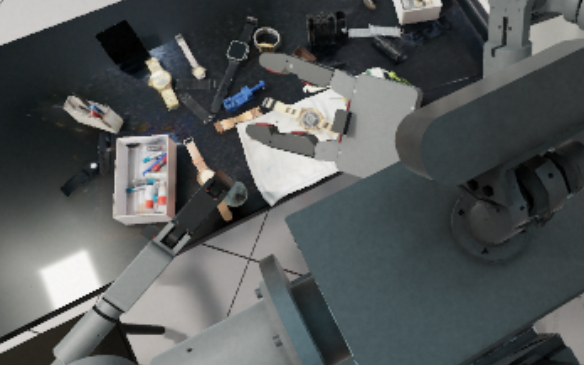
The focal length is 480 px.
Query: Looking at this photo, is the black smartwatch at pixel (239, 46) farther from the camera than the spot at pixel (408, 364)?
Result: Yes.
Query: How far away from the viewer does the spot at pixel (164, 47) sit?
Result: Its depth is about 118.7 centimetres.
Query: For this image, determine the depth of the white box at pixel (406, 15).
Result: 112.4 centimetres, roughly.
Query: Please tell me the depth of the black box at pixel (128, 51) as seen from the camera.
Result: Its depth is about 113.5 centimetres.
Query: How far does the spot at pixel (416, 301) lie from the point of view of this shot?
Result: That's 39.1 centimetres.
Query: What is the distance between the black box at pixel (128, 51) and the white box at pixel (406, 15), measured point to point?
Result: roughly 62.7 centimetres
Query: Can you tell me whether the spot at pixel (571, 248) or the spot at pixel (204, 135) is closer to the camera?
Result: the spot at pixel (571, 248)
